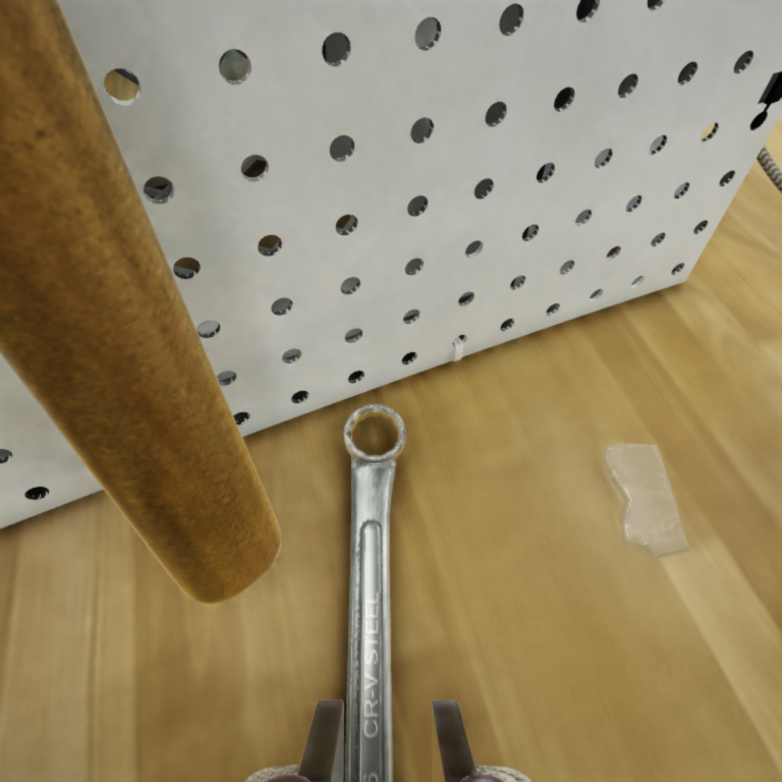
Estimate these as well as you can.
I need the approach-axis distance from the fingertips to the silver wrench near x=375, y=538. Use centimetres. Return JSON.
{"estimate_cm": 5.1}

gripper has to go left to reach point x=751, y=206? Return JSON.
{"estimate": false}

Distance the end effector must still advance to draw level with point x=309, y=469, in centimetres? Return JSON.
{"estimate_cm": 7.4}

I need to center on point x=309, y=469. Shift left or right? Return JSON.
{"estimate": "left"}

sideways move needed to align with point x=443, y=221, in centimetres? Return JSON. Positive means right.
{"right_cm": 1.9}

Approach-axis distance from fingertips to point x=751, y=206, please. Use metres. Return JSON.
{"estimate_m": 0.178}

